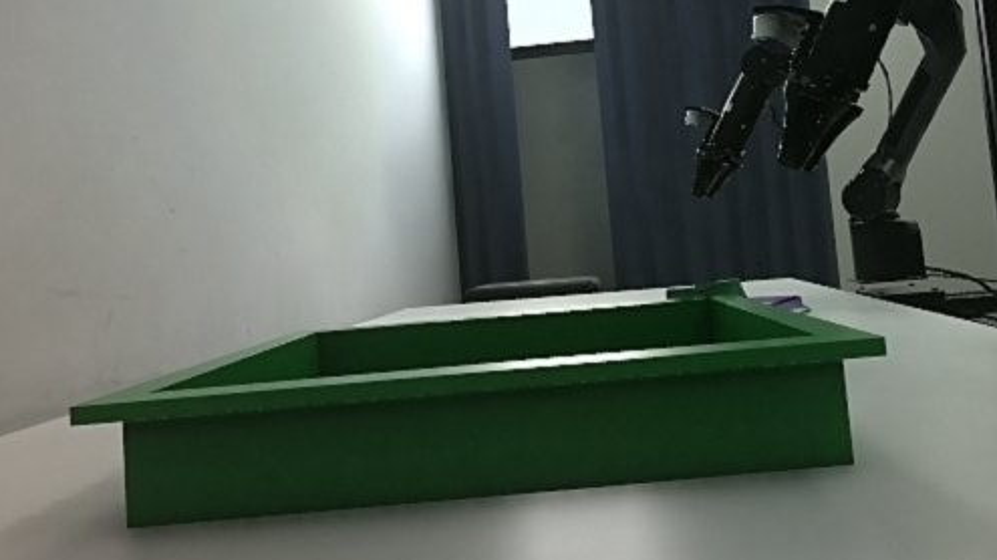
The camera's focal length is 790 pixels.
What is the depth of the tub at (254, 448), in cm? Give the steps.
Actual size ≈ 31.6 cm
Edges: (123, 438), (843, 374)
Size in pixels = √((843 − 123)² + (438 − 374)²) = 723 px
Distance from the camera = focal length × actual size ÷ size in pixels = 790 × 31.6 ÷ 723 = 34.5 cm
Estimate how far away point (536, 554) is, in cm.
27.5
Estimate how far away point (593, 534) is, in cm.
29.0
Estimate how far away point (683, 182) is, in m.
2.121
